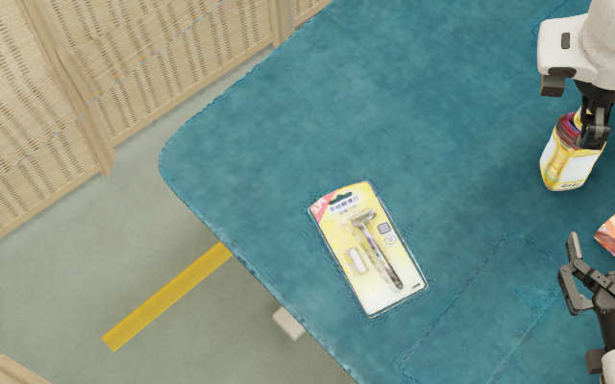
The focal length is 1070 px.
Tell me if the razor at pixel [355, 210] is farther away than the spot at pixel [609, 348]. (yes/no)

yes

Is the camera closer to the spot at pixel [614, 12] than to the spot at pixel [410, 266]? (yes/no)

yes

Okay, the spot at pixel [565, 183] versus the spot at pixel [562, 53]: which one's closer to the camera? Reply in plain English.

Of the spot at pixel [565, 183] and the spot at pixel [562, 53], the shallower in depth is the spot at pixel [562, 53].

